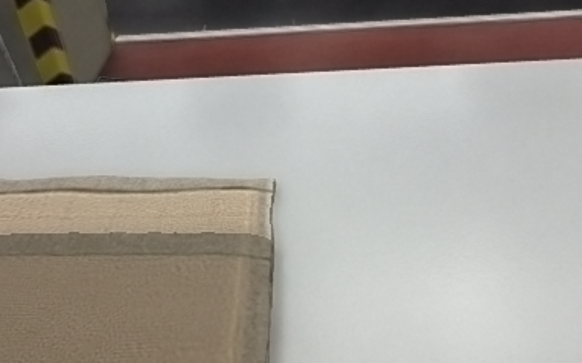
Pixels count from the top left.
By my estimate, the point at (x=119, y=346) is 205 mm from the camera.
Along the camera's viewing axis, the point at (x=214, y=308) is 219 mm out.
By my estimate, the point at (x=278, y=319) is 226 mm from the camera.
